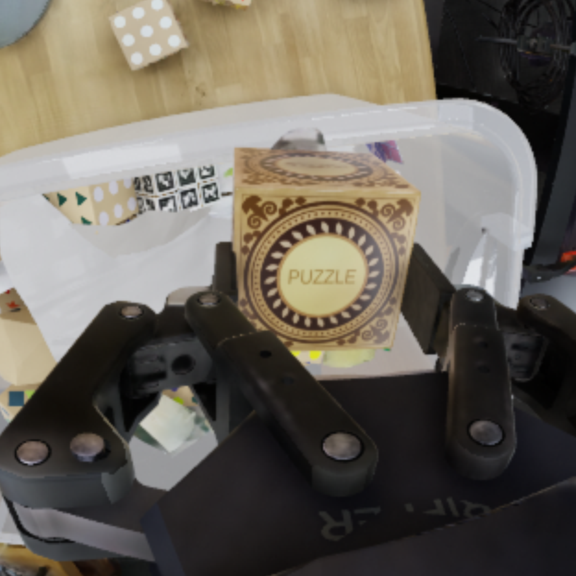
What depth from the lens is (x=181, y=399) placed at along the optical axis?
1.533 feet

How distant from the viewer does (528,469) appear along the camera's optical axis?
0.079m

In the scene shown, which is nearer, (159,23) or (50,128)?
(159,23)

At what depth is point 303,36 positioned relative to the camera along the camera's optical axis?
459 millimetres

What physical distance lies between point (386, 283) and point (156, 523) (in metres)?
0.115

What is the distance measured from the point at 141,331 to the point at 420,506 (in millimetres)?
69

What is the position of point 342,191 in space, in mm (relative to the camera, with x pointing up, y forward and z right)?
(28, 148, 16)

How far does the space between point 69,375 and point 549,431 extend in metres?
0.093

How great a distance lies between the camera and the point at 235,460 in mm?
81

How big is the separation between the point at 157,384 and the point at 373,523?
0.222 feet

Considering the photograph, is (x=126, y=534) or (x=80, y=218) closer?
(x=126, y=534)

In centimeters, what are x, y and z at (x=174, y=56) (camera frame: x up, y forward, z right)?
(22.6, 44.9, -11.0)

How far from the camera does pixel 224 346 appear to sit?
0.100 m

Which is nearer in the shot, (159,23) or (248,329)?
(248,329)

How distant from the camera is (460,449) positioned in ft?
0.255

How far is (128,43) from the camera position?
0.388 metres

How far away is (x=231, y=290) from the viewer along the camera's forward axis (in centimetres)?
13.2
